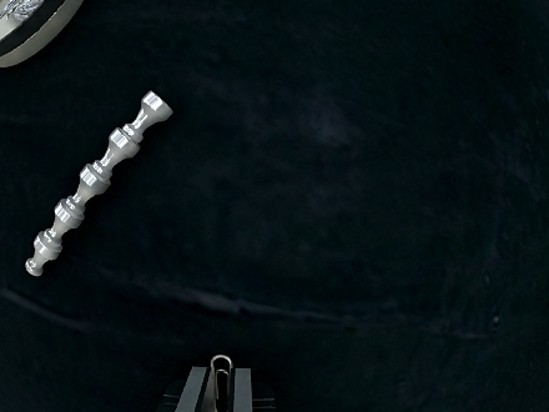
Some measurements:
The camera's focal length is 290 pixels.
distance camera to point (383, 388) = 10.0 cm
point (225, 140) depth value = 9.4 cm
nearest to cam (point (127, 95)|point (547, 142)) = point (127, 95)
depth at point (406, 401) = 10.2 cm
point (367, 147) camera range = 9.9 cm
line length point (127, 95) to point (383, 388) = 15.4 cm
